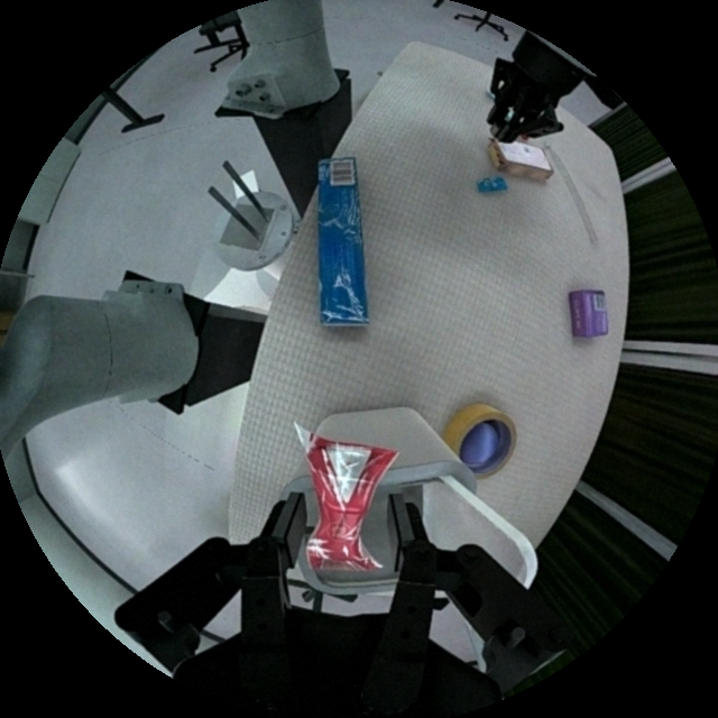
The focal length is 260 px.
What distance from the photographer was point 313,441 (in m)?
0.118

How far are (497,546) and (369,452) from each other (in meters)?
0.092

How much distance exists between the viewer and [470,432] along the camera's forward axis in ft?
0.958

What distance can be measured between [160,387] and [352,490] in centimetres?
30.0

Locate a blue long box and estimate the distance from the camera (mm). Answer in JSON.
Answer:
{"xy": [346, 229], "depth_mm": 254}

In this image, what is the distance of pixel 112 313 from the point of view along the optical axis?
16.9 cm

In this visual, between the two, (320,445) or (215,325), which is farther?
(215,325)

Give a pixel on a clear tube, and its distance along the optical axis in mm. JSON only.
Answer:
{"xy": [559, 162], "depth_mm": 268}

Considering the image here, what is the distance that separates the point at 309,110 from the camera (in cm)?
26.4

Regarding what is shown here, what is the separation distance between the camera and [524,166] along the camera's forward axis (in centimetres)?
25.7

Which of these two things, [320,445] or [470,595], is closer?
[470,595]

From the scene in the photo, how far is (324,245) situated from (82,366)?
27.1cm

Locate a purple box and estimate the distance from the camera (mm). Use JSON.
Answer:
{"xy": [590, 322], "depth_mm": 271}

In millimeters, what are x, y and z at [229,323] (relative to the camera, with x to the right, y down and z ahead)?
(-202, -55, 361)

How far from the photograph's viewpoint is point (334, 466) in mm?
117

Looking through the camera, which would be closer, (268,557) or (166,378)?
(268,557)

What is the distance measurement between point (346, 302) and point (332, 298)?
15 millimetres

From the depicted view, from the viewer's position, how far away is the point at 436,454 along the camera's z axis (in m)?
0.164

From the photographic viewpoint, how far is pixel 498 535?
97 millimetres

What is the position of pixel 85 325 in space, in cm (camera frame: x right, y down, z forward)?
(-23.9, -2.9, 12.9)
